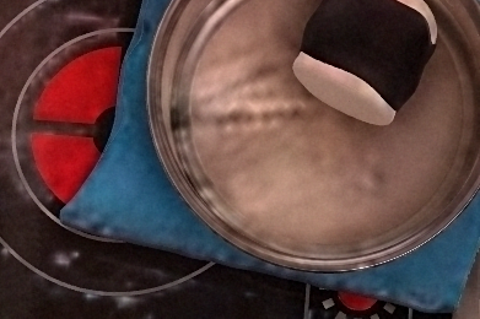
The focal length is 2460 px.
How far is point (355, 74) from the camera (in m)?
0.659
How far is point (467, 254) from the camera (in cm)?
67.6
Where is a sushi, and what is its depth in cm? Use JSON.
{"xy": [356, 71], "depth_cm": 65.9}
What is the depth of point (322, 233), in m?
0.678
